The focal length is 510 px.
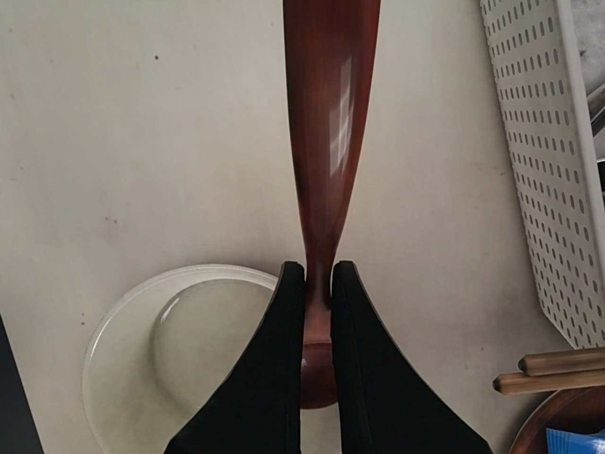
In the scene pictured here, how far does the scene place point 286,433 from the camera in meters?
0.09

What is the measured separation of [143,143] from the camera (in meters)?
0.26

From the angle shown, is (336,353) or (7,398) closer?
(336,353)

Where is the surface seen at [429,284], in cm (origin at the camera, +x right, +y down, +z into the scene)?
(6.9, 3.1, 27.6)

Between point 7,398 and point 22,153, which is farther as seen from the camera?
point 7,398

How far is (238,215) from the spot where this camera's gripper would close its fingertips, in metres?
0.13

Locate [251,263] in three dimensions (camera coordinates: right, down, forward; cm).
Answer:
(-2.8, 1.9, 27.4)

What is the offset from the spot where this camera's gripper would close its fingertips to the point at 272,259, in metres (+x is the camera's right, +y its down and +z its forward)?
(-0.020, 0.000, 0.125)

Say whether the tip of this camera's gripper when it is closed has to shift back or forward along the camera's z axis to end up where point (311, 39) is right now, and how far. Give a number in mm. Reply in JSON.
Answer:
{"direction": "back", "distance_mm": 65}

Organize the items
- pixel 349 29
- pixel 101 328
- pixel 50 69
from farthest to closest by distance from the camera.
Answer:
pixel 50 69, pixel 101 328, pixel 349 29

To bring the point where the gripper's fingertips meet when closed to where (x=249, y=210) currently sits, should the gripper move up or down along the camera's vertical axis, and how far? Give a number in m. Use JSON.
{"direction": "up", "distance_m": 0.026}

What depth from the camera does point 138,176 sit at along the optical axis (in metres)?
0.26

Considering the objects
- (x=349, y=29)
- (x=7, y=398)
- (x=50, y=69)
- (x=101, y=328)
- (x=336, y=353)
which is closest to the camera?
(x=349, y=29)

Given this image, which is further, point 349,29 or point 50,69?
point 50,69

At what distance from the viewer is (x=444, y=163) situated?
0.26m

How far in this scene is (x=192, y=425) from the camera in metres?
0.09

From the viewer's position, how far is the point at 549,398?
10.76 inches

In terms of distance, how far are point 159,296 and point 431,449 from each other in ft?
0.59

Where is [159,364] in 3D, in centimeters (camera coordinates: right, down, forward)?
(-7.8, 7.5, 27.8)

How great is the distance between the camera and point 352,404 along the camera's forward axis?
97mm

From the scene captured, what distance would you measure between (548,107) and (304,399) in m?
0.15

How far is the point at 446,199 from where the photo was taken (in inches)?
10.42

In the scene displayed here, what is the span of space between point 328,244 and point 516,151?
16.2cm

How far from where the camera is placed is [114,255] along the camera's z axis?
274 mm

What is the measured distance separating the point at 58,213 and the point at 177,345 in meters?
0.10

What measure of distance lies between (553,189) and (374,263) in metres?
0.10

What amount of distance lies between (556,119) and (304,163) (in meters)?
0.13
